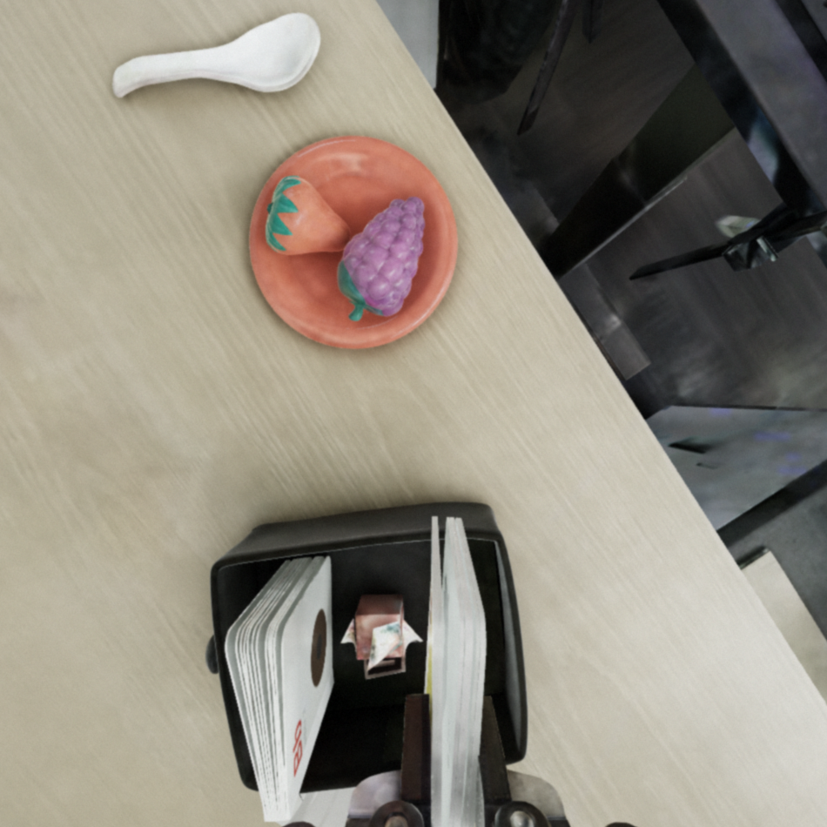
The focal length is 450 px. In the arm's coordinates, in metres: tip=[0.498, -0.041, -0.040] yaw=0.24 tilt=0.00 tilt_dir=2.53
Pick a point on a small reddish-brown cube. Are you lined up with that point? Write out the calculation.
Small reddish-brown cube: at (373, 624)
Spot straight below the gripper: (442, 633)
Offset right in the picture: about -0.039 m
Offset up in the picture: about -0.043 m (measured in the arm's xy plane; from this camera angle, the point appears above the landing spot)
Picture right, in the arm's axes = (cos(yaw), sin(yaw)) = (cos(0.24), sin(0.24)) = (0.971, 0.238)
Picture up, in the arm's axes = (-sin(yaw), cos(yaw)) = (-0.238, 0.971)
Move = offset right * picture right + offset up * picture up = -0.039 * (0.971, 0.238) + (-0.043) * (-0.238, 0.971) = (-0.028, -0.051) m
Target = tip + move = (0.498, -0.041) + (-0.028, -0.051) = (0.470, -0.092) m
Distance to move = sqrt((-0.028)^2 + (-0.051)^2) = 0.058 m
Lined up (within 0.02 m)? 0.058 >= 0.02, so no
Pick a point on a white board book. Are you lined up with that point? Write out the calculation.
White board book: at (292, 615)
Spot straight below the gripper: (442, 633)
Offset right in the picture: about -0.072 m
Offset up in the picture: about -0.007 m (measured in the arm's xy plane; from this camera angle, the point appears above the landing spot)
Picture right, in the arm's axes = (cos(yaw), sin(yaw)) = (cos(0.24), sin(0.24)) = (0.971, 0.238)
Picture up, in the arm's axes = (-sin(yaw), cos(yaw)) = (-0.238, 0.971)
Move = offset right * picture right + offset up * picture up = -0.072 * (0.971, 0.238) + (-0.007) * (-0.238, 0.971) = (-0.068, -0.024) m
Target = tip + move = (0.498, -0.041) + (-0.068, -0.024) = (0.430, -0.065) m
Distance to move = sqrt((-0.068)^2 + (-0.024)^2) = 0.072 m
Lined up (within 0.02 m)? 0.072 >= 0.02, so no
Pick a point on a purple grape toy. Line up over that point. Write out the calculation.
Purple grape toy: at (383, 241)
Spot straight below the gripper: (442, 633)
Offset right in the picture: about -0.032 m
Offset up in the picture: about 0.187 m
Picture right, in the arm's axes = (cos(yaw), sin(yaw)) = (cos(0.24), sin(0.24)) = (0.971, 0.238)
Picture up, in the arm's axes = (-sin(yaw), cos(yaw)) = (-0.238, 0.971)
Move = offset right * picture right + offset up * picture up = -0.032 * (0.971, 0.238) + 0.187 * (-0.238, 0.971) = (-0.076, 0.174) m
Target = tip + move = (0.498, -0.041) + (-0.076, 0.174) = (0.422, 0.133) m
Distance to move = sqrt((-0.076)^2 + 0.174^2) = 0.190 m
Lined up to begin with (within 0.02 m)? 0.190 >= 0.02, so no
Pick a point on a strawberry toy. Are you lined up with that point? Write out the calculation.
Strawberry toy: at (288, 213)
Spot straight below the gripper: (442, 633)
Offset right in the picture: about -0.085 m
Offset up in the picture: about 0.201 m
Picture right, in the arm's axes = (cos(yaw), sin(yaw)) = (cos(0.24), sin(0.24)) = (0.971, 0.238)
Picture up, in the arm's axes = (-sin(yaw), cos(yaw)) = (-0.238, 0.971)
Move = offset right * picture right + offset up * picture up = -0.085 * (0.971, 0.238) + 0.201 * (-0.238, 0.971) = (-0.130, 0.175) m
Target = tip + move = (0.498, -0.041) + (-0.130, 0.175) = (0.368, 0.134) m
Distance to move = sqrt((-0.130)^2 + 0.175^2) = 0.218 m
Lined up (within 0.02 m)? 0.218 >= 0.02, so no
